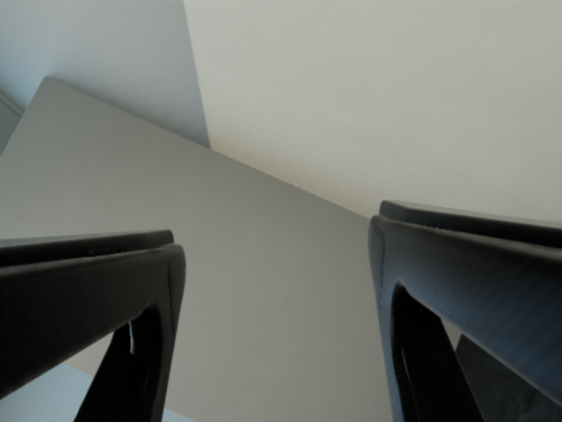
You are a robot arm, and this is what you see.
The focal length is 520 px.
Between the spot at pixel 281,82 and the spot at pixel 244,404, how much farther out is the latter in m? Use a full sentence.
The range offset of the spot at pixel 244,404 beyond the spot at pixel 281,82 is 0.49m.
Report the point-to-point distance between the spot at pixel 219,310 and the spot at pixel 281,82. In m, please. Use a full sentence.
The real-world distance between the spot at pixel 219,310 and the spot at pixel 281,82 is approximately 0.70m.
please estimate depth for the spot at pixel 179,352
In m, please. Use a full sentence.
The spot at pixel 179,352 sits 1.27m from the camera.
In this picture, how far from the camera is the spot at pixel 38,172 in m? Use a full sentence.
Seen from the camera, the spot at pixel 38,172 lies at a depth of 1.31m.
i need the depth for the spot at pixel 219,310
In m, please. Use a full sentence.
The range from the camera to the spot at pixel 219,310 is 1.30m.
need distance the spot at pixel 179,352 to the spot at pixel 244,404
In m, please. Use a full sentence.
In the real scene, the spot at pixel 179,352 and the spot at pixel 244,404 are separated by 0.20m, point to point.
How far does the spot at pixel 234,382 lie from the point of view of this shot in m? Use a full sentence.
In camera coordinates, the spot at pixel 234,382 has a depth of 1.27m.
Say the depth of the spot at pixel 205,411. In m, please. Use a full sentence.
In this image, the depth of the spot at pixel 205,411 is roughly 1.26m.
